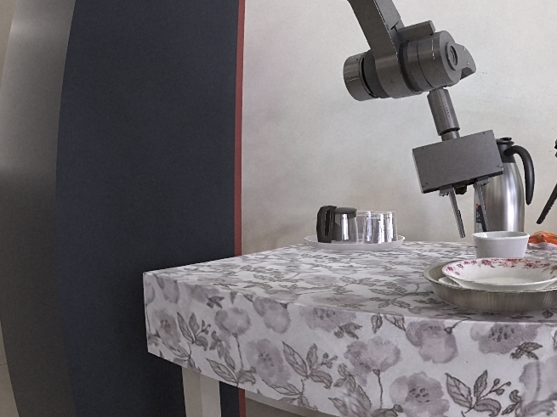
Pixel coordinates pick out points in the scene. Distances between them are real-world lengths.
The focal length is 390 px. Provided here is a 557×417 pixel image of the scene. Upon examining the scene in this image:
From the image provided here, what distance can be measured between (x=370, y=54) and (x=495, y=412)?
0.471 metres

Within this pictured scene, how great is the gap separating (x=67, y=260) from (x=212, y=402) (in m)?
0.399

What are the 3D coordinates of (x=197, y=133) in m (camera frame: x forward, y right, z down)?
(0.996, -0.212, -0.193)

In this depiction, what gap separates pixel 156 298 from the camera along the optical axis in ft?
2.213

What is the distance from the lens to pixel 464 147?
67.4 cm

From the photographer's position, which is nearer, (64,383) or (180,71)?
(64,383)

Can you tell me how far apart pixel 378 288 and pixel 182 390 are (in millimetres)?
664

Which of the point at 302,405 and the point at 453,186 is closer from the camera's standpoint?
the point at 302,405

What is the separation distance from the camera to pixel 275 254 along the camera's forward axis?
95.2 cm

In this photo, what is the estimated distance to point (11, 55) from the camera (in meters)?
0.946

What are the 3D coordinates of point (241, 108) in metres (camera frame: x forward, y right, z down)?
(1.134, -0.112, -0.297)

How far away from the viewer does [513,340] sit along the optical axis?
368 millimetres

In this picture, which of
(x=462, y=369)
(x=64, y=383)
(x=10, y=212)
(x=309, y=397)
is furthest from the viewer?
(x=10, y=212)

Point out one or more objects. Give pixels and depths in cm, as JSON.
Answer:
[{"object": "round tray", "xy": [377, 246], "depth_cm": 97.6}, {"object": "glass teapot", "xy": [334, 233], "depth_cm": 104.9}, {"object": "shallow metal dish", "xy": [503, 298], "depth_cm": 38.5}]

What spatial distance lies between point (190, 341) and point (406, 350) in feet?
1.184

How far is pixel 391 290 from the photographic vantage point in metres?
0.570

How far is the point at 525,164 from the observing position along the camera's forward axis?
0.735 m

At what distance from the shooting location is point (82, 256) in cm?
73.6
